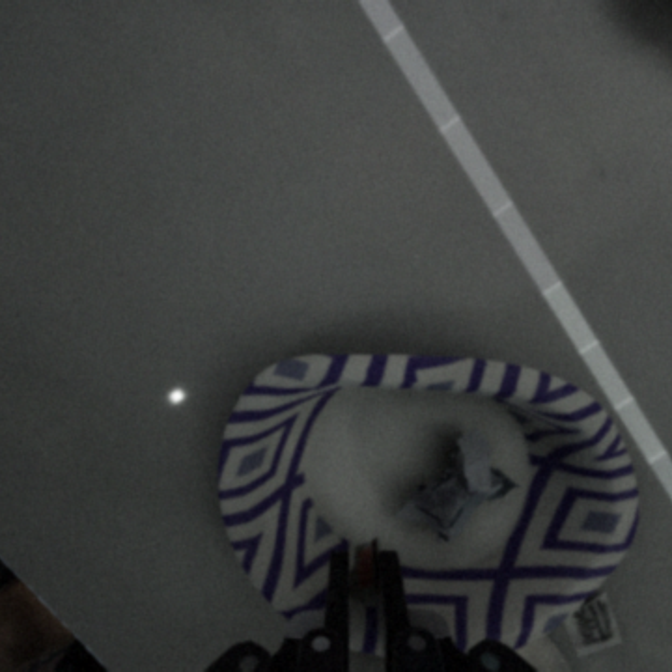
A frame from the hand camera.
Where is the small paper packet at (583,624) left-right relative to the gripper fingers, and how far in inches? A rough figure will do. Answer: Right: 4 in.
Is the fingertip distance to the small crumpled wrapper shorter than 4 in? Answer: Yes.
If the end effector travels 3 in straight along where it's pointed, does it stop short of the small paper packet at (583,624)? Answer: No.
